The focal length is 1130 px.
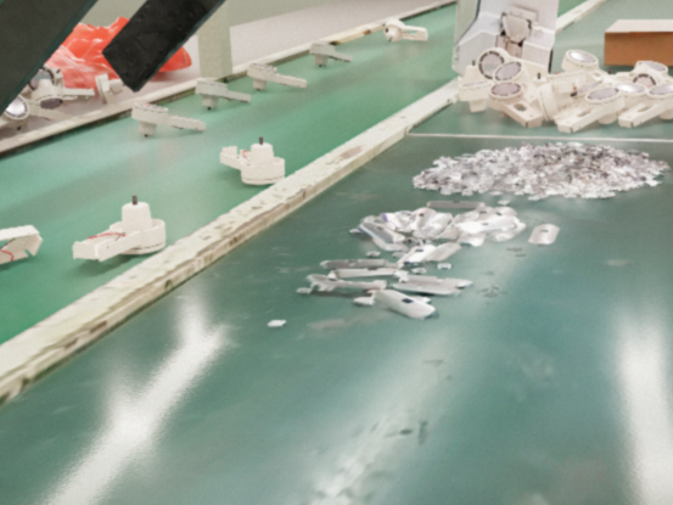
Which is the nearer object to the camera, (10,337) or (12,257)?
(10,337)

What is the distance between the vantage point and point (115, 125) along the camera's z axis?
1.491m

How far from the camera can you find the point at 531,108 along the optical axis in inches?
53.67

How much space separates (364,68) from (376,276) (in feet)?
3.866

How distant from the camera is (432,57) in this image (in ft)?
6.707

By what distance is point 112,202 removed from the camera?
42.19 inches

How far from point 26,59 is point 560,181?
2.339 feet

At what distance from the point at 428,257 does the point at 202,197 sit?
30.9cm

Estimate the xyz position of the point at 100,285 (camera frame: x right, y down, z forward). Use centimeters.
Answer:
(-17.3, 2.4, 82.3)

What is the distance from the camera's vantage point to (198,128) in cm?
141.2

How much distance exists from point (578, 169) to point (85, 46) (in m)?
1.163

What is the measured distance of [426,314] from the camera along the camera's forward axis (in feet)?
2.377

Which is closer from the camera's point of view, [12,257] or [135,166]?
[12,257]

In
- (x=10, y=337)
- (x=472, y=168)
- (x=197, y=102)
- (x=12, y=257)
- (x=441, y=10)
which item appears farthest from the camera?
(x=441, y=10)

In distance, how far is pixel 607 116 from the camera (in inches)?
52.47

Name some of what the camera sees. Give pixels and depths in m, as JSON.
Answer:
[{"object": "brown cardboard box", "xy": [634, 39], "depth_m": 1.806}, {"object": "oval cover", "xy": [403, 301], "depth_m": 0.741}, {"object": "white plastic housing", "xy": [156, 117], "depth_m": 1.380}]

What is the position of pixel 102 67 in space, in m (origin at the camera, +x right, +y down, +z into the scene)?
(-0.366, -0.290, 1.761)

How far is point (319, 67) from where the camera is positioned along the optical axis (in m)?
1.985
